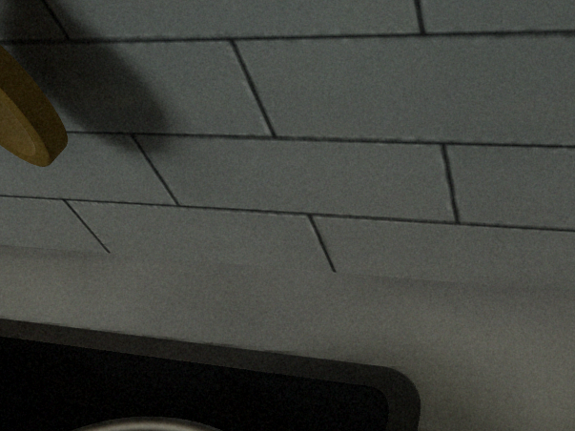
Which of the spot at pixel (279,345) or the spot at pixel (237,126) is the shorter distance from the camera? the spot at pixel (237,126)
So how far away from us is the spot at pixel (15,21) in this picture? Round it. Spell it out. eight inches
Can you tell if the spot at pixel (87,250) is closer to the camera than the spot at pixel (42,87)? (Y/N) N
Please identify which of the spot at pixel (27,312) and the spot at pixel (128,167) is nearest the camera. the spot at pixel (128,167)
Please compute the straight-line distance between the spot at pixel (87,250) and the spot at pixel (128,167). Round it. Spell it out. three inches
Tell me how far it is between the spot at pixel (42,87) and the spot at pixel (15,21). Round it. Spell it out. one inch
